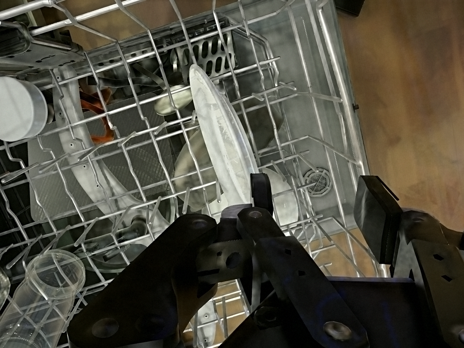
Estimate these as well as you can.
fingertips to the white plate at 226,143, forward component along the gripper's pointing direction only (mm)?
About 225 millimetres.

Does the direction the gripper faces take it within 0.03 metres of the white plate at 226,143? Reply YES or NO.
NO.

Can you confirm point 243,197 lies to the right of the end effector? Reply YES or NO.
NO.

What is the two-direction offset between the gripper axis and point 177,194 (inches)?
Left 4.6 inches, down 5.5 inches.

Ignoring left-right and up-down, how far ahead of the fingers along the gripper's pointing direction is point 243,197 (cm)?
About 22.5 centimetres.

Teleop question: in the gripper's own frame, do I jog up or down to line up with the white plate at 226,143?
Down.

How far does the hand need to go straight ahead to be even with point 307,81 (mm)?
About 276 millimetres.

